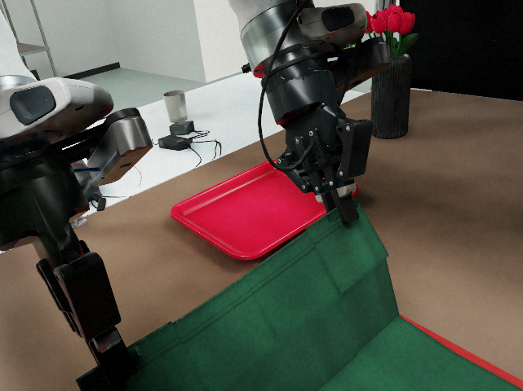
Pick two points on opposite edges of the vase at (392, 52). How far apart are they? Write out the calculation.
True span ≈ 32.8 cm
Edges: (390, 5), (398, 138)
Span in the image = √((398 − 390)² + (138 − 5)²) = 133 px
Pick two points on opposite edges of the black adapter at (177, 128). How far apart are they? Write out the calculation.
True span ≈ 8.1 cm
Edges: (169, 129), (193, 127)
Span in the image = √((193 − 169)² + (129 − 127)²) = 24 px
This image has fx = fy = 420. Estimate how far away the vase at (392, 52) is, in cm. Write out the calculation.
Depth = focal length × true span / span in the image = 420 × 32.8 / 133 = 103.6 cm
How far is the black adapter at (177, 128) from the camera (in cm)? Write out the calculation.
Depth = focal length × true span / span in the image = 420 × 8.1 / 24 = 141.8 cm
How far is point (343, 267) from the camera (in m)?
0.440
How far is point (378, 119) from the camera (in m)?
1.113
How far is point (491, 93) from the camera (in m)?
1.272
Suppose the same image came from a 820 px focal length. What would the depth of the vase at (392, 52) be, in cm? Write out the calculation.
Depth = focal length × true span / span in the image = 820 × 32.8 / 133 = 202.2 cm
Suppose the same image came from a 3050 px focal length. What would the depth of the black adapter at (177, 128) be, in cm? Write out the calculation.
Depth = focal length × true span / span in the image = 3050 × 8.1 / 24 = 1029.4 cm
